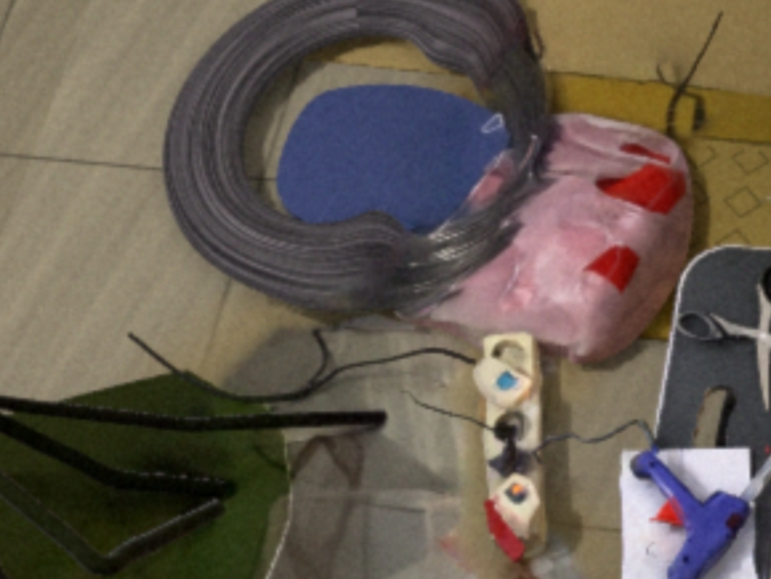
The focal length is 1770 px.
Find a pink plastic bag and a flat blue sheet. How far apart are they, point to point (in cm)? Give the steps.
Pink plastic bag: at (612, 181), depth ≈ 201.0 cm
Flat blue sheet: at (413, 176), depth ≈ 204.8 cm
Gap in the image plane ≈ 23.0 cm
Depth gap = 204.8 − 201.0 = 3.8 cm
Straight-line distance = √(gap in the image plane² + depth gap²) = √(23.0² + 3.8²) = 23.3 cm
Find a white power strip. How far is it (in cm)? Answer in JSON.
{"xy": [517, 484], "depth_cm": 184.7}
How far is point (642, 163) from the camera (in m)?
2.013
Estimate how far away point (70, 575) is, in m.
1.918
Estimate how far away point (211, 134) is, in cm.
209.9
